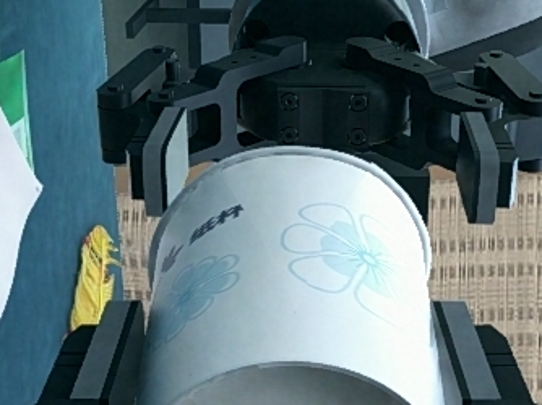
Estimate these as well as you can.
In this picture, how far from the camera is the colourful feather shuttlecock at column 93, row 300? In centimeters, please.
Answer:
76.7
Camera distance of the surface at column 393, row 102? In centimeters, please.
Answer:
31.9
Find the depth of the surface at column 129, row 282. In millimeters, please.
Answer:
1101
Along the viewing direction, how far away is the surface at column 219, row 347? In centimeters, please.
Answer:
15.3
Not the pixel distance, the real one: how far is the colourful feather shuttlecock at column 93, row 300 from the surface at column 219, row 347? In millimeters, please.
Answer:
631
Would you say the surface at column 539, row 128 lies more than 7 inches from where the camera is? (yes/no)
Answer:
Yes.
